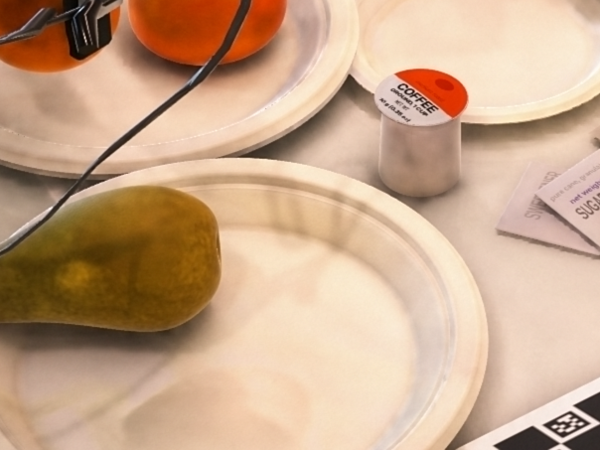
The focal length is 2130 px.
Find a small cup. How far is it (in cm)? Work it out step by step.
Location: (433, 125)
Endpoints: (421, 68), (421, 196)
Span in the image = 196 - 68 = 128 px
Real span ≈ 5.9 cm
Depth = focal length · real span / span in the image = 2130 · 5.9 / 128 = 98.2 cm
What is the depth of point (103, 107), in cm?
101.5
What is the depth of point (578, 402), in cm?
87.2
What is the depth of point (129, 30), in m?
1.066
